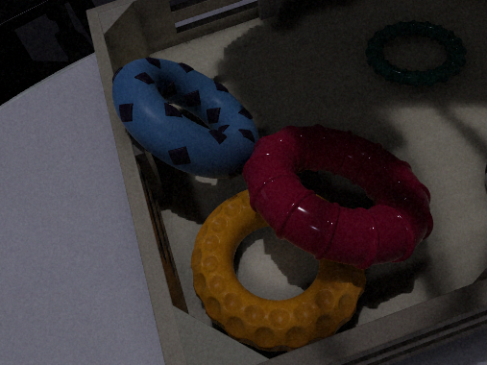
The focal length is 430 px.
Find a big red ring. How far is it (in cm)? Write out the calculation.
Pixel: (374, 239)
Endpoints: (252, 151), (423, 240)
Size in the image = sqrt((423 - 252)^2 + (240 - 151)^2) = 193 px
Actual size: about 8.8 cm
Distance = focal length * actual size / size in the image = 430 * 8.8 / 193 = 19.6 cm
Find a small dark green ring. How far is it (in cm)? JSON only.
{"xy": [375, 46], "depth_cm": 30.6}
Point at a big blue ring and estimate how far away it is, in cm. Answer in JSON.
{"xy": [178, 84], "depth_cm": 27.2}
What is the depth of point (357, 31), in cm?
33.5
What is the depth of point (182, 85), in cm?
27.4
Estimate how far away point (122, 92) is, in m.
0.23
